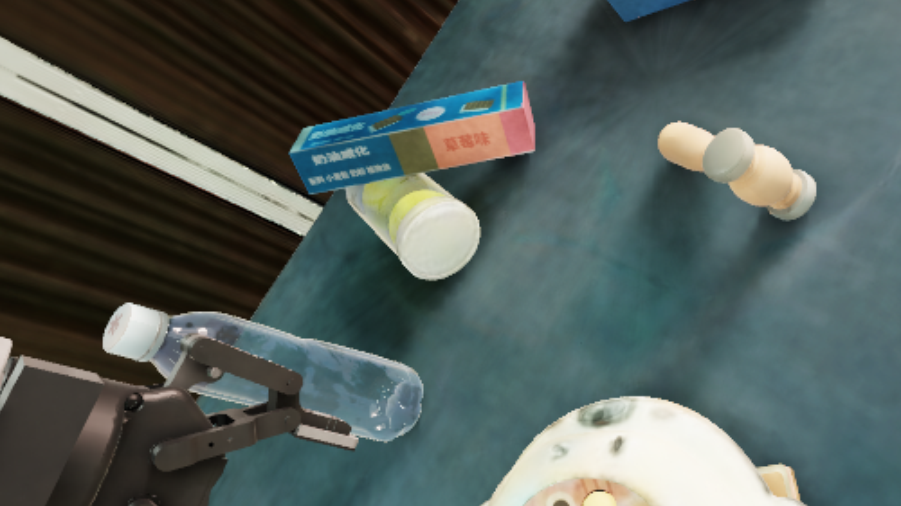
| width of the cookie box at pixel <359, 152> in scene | 6.2 cm |
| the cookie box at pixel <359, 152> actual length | 21.5 cm |
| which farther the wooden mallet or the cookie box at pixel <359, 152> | the cookie box |
